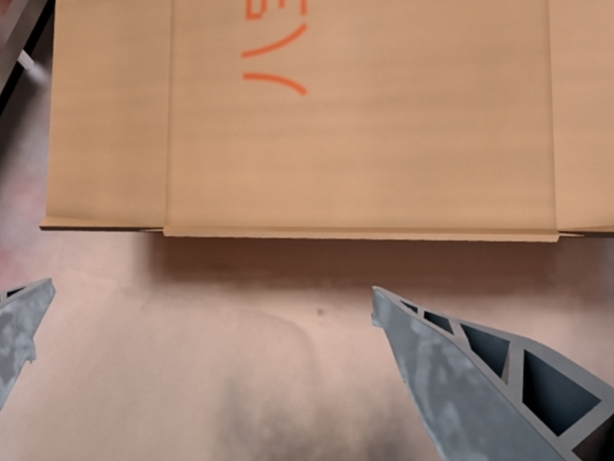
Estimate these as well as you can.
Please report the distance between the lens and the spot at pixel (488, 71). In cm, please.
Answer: 18.0 centimetres
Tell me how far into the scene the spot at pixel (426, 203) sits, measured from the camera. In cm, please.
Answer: 18.0 centimetres
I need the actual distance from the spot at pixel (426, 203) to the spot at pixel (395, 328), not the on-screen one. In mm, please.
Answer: 78 millimetres
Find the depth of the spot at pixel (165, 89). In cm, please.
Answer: 19.0 centimetres
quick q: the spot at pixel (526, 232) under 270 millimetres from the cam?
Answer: yes
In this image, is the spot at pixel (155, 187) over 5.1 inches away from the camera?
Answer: yes
